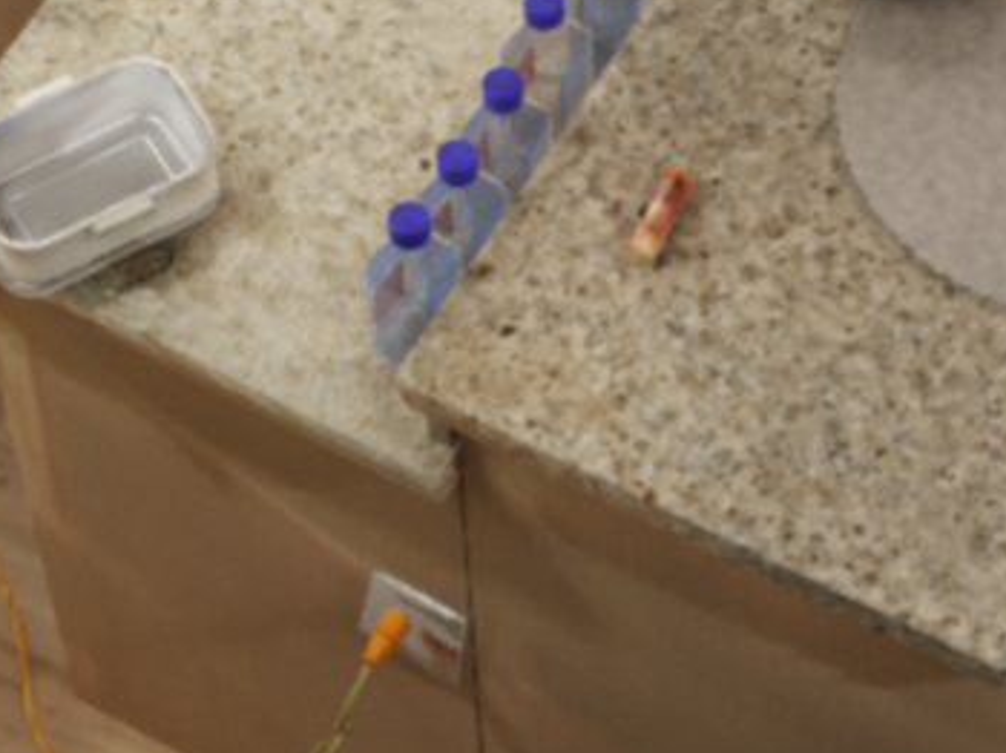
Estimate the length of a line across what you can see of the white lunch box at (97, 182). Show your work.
Actual size ≈ 14.1 cm
Edges: (49, 83), (127, 244)
Apparent size = √((127 − 49)² + (244 − 83)²) = 179 px
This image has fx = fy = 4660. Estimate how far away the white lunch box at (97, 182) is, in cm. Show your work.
Distance from the camera = focal length × actual size ÷ apparent size = 4660 × 14.1 ÷ 179 = 367.1 cm
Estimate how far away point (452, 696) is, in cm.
384.3
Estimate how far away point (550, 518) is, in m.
3.48
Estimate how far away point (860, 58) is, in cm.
348.1
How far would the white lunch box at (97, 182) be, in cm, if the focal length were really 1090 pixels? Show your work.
Distance from the camera = focal length × actual size ÷ apparent size = 1090 × 14.1 ÷ 179 = 85.9 cm
